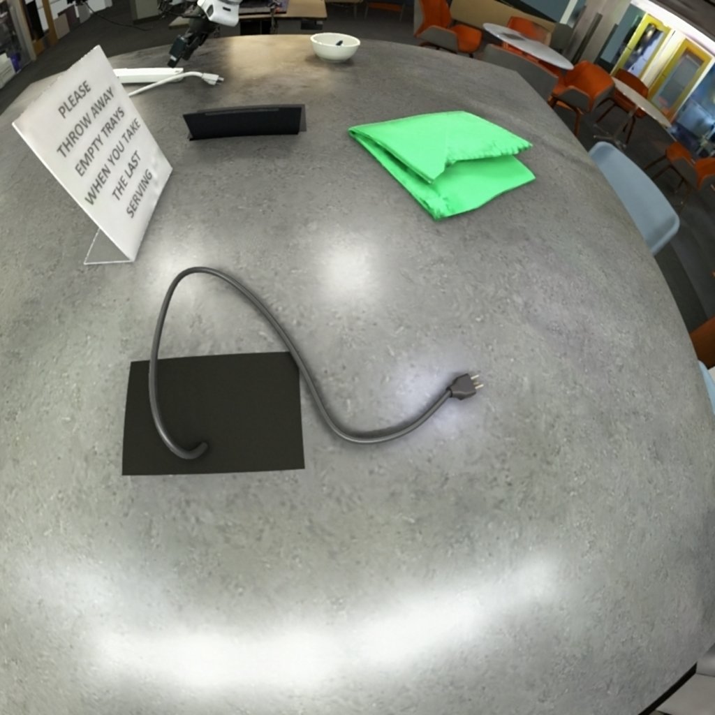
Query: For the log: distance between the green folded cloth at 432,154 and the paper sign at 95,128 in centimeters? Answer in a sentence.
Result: Measured in 3D, the distance from the green folded cloth at 432,154 to the paper sign at 95,128 is 52.7 centimeters.
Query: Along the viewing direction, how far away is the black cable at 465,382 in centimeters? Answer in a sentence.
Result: The camera sees the black cable at 465,382 at a depth of 40.1 centimeters.
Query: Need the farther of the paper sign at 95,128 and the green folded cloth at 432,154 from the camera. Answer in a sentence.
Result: Comparing the paper sign at 95,128 with the green folded cloth at 432,154, the object at greater depth is the green folded cloth.
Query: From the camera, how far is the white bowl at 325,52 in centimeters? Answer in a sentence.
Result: The white bowl at 325,52 has a depth from the camera of 70.1 centimeters.
